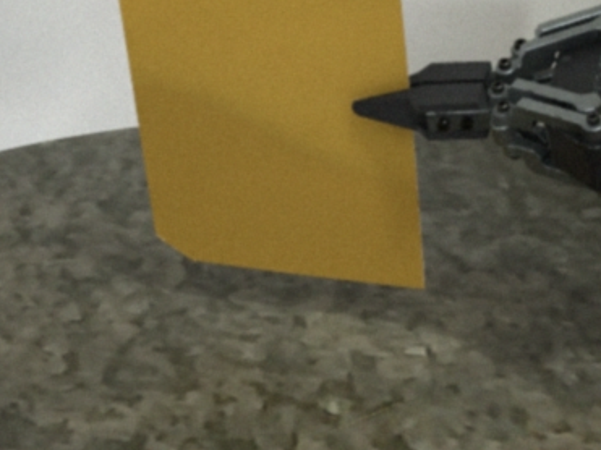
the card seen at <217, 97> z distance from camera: 0.859 m
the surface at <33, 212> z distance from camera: 1.040 m
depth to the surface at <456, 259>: 0.994 m
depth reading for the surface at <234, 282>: 0.971 m
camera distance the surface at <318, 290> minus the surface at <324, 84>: 0.126 m
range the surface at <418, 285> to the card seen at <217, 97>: 0.132 m
